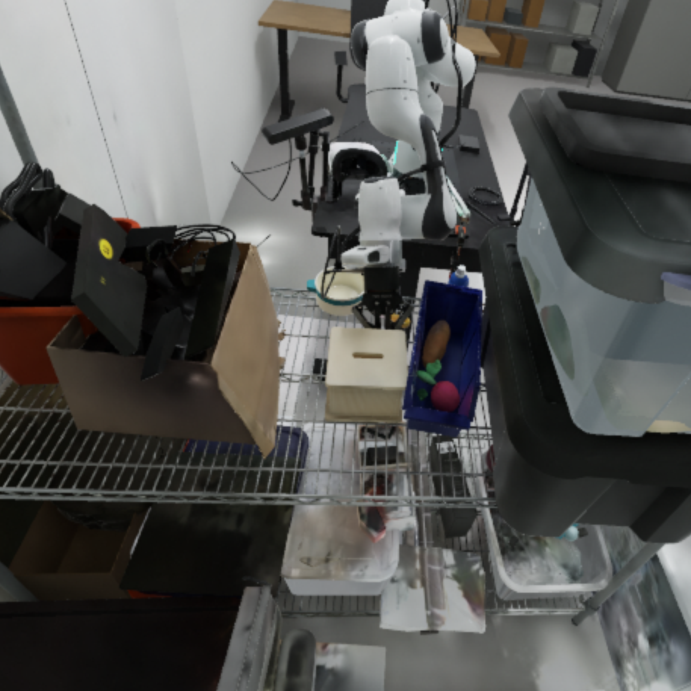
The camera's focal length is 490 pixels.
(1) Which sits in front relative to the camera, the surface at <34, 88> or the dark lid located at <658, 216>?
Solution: the dark lid located at <658, 216>
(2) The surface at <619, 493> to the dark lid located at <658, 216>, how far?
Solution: 47.2 centimetres
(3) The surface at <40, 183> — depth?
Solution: 106.4 centimetres
